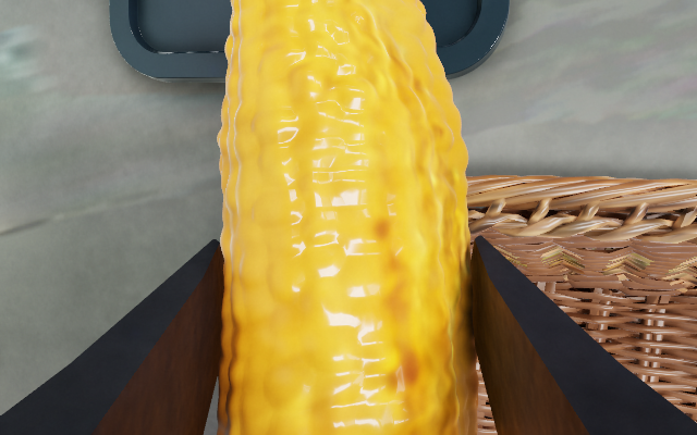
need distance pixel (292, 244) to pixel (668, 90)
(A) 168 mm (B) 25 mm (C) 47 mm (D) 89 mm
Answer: A
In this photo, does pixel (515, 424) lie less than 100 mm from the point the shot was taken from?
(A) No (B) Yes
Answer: B
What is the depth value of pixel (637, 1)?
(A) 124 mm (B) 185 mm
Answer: B
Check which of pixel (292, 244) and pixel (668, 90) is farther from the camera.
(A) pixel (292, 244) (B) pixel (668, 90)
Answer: B
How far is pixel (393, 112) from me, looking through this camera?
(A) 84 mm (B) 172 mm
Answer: A
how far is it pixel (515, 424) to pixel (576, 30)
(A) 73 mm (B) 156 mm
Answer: B
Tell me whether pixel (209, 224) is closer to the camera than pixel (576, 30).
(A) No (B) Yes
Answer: A
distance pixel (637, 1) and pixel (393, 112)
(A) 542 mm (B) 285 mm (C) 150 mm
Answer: C
